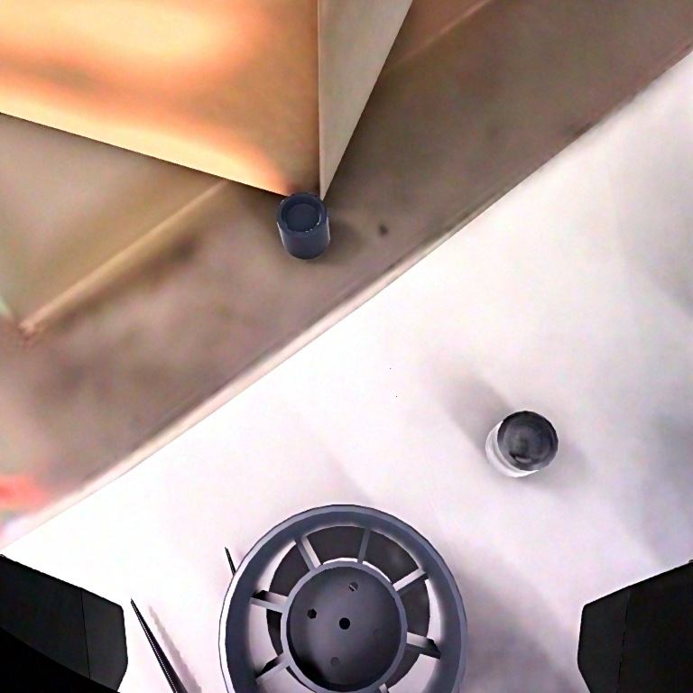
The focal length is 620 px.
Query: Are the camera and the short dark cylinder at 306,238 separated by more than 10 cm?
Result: yes
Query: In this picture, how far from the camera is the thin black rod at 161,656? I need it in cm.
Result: around 18.1 cm
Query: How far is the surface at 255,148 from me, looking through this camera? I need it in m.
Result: around 0.206 m
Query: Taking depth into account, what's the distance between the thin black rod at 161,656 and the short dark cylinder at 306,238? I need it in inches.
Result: around 5.3 in
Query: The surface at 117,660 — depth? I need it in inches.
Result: around 3.9 in
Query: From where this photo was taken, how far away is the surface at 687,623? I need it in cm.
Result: around 7.3 cm
